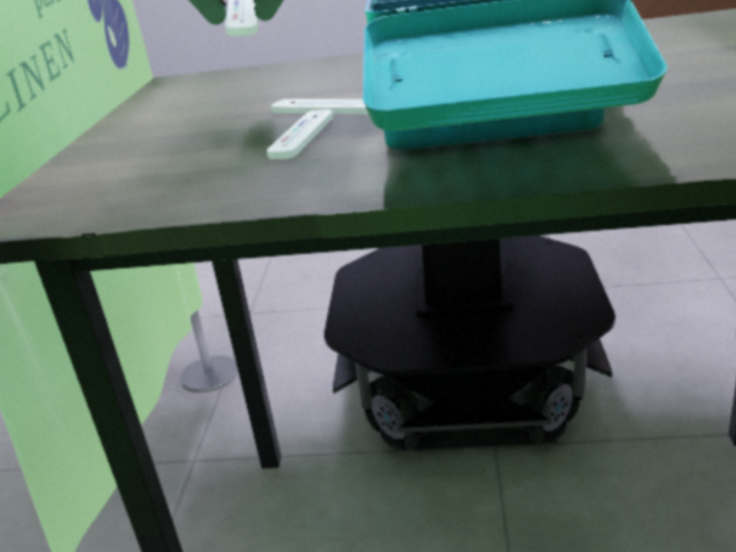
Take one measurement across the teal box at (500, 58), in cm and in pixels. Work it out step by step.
True size ≈ 22.6 cm
Opposite edges: (363, 72), (654, 43)
Apparent size = √((654 − 363)² + (72 − 43)²) = 292 px
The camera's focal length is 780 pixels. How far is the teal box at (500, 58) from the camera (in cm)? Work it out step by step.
Distance from the camera = focal length × true size / apparent size = 780 × 22.6 / 292 = 60.4 cm
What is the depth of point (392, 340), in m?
1.379
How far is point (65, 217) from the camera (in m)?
0.714
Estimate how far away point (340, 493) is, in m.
1.431
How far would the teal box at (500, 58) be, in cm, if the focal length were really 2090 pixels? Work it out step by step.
Distance from the camera = focal length × true size / apparent size = 2090 × 22.6 / 292 = 161.8 cm
